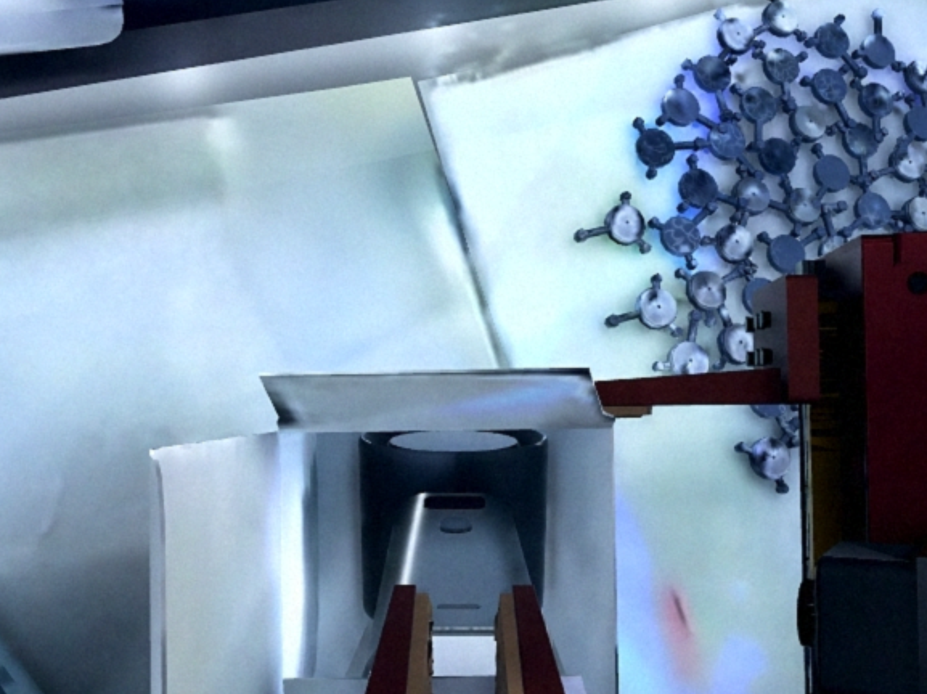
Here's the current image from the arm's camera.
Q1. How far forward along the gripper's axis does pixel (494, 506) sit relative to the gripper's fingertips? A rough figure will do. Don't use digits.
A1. Eleven centimetres.

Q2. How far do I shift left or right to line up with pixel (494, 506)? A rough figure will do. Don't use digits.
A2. One centimetre right.

